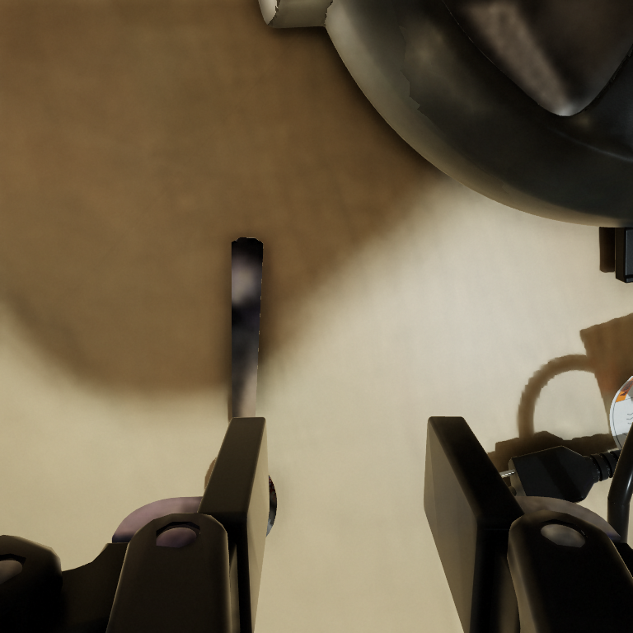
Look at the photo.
Query: Between the spoon near (241, 316) and pixel (433, 533), which is nearer the lens?
A. pixel (433, 533)
B. the spoon near (241, 316)
Result: A
Query: Next, the distance between pixel (433, 533) and the spoon near (241, 316).
A. 14 centimetres
B. 7 centimetres
Result: A
Query: For this image, determine the depth of pixel (560, 162).
A. 18 centimetres
B. 9 centimetres
Result: A
Query: Estimate how far pixel (560, 162) lies from pixel (67, 478) in the physical scene.
A. 14 centimetres
B. 42 centimetres
C. 24 centimetres
Result: C
Query: What's the z-distance of pixel (25, 272) from the camera?
A. 23 centimetres
B. 10 centimetres
C. 49 centimetres
D. 5 centimetres
Result: A
Query: From this vantage point, how far off is pixel (101, 465)?
A. 6 centimetres
B. 12 centimetres
C. 25 centimetres
D. 51 centimetres
Result: C
Query: Along the viewing direction, how far away is pixel (147, 373)?
A. 52 centimetres
B. 35 centimetres
C. 77 centimetres
D. 24 centimetres
Result: D
